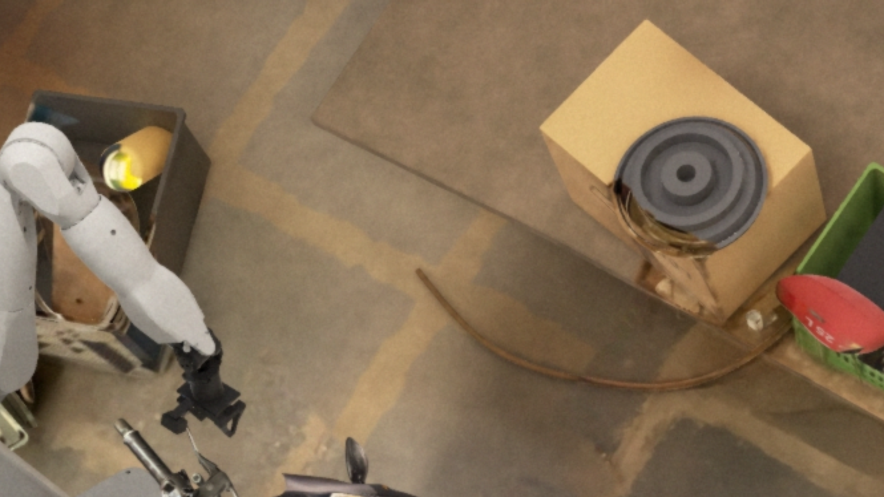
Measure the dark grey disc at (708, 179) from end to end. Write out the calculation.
True size ≈ 35.2 cm
Edge pixels: (615, 211), (765, 161)
Apparent size = √((765 − 615)² + (211 − 161)²) = 158 px
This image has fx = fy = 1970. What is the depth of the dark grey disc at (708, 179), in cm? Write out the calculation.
Distance from the camera = focal length × true size ÷ apparent size = 1970 × 35.2 ÷ 158 = 438.9 cm
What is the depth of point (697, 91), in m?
4.55
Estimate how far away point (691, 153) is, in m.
4.41
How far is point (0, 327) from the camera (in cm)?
346.1
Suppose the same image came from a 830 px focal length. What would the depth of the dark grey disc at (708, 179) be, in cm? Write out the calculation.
Distance from the camera = focal length × true size ÷ apparent size = 830 × 35.2 ÷ 158 = 184.9 cm
